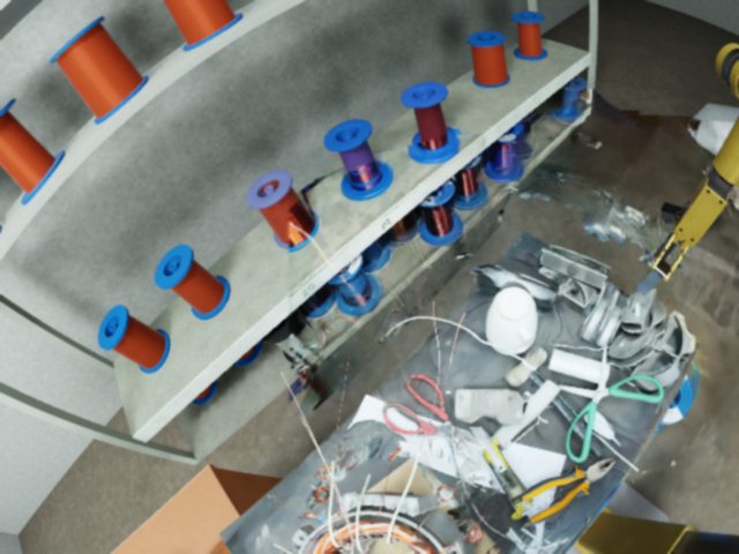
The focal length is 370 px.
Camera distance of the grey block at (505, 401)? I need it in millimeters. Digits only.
581
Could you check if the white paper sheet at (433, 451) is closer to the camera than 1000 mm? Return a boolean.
true
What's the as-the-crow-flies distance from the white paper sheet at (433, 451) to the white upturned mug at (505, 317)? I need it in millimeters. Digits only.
268
